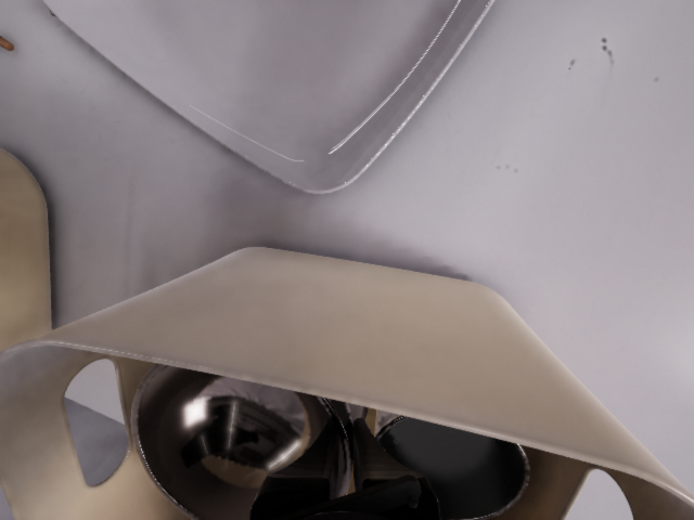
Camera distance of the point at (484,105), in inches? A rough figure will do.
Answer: 7 inches
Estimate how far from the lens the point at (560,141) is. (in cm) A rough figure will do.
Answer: 18 centimetres
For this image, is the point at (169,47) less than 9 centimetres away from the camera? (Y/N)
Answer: N
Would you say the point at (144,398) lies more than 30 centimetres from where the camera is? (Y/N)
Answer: N
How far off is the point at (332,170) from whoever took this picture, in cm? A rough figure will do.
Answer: 18 centimetres
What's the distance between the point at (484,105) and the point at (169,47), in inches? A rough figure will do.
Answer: 8 inches
